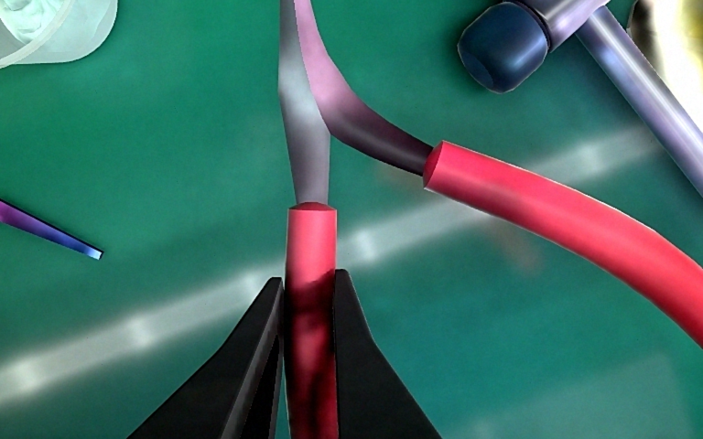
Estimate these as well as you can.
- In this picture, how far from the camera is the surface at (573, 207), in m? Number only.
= 0.127
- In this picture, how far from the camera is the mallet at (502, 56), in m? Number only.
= 0.175
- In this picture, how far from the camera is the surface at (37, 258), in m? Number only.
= 0.205
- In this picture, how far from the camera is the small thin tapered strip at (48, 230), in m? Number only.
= 0.200
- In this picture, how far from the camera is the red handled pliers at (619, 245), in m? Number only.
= 0.127
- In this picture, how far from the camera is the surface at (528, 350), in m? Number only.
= 0.218
